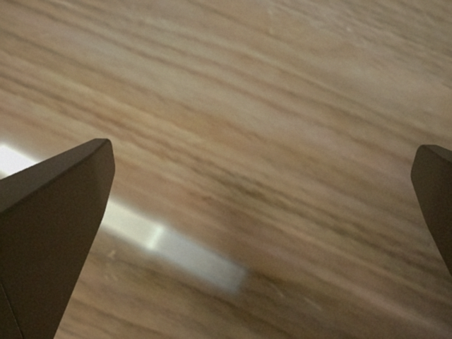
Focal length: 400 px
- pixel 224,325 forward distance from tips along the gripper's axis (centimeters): 0.8
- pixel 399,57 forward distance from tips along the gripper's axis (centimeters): 7.2
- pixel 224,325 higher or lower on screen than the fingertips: lower
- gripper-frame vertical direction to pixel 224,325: down
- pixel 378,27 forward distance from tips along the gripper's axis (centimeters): 8.0
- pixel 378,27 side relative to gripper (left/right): right
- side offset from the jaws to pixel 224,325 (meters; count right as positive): -0.011
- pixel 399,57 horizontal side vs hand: right
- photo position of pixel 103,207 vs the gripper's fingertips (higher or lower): lower
